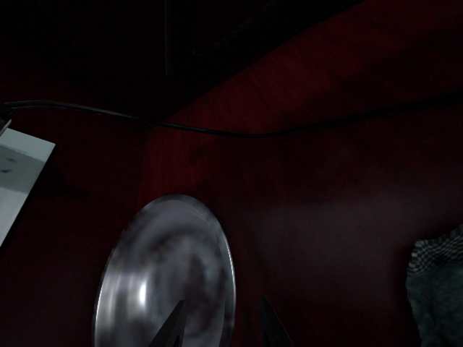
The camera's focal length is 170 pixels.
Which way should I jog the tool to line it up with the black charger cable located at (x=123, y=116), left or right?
left
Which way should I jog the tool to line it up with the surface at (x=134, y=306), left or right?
left
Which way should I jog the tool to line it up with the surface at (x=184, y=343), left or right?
left
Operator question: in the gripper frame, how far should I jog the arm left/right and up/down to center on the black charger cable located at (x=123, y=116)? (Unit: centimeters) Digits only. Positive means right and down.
(-8.3, -11.2)
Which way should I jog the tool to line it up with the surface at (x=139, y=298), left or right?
left
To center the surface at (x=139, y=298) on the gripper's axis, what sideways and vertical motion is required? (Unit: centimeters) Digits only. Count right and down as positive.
(-10.3, 9.2)
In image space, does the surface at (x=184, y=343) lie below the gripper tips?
yes
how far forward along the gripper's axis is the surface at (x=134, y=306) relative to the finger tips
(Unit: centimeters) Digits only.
6.3
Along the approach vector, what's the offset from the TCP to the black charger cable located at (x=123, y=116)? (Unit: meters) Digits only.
0.070
